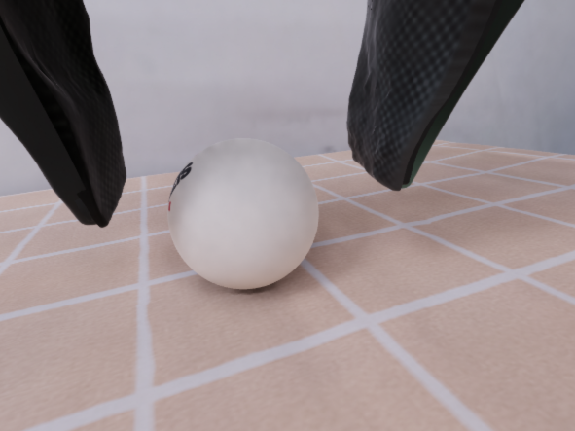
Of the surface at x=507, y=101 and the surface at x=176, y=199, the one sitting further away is the surface at x=507, y=101.
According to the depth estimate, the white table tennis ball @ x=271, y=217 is 6.5 cm from the camera.
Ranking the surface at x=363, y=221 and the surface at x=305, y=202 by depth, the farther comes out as the surface at x=363, y=221.
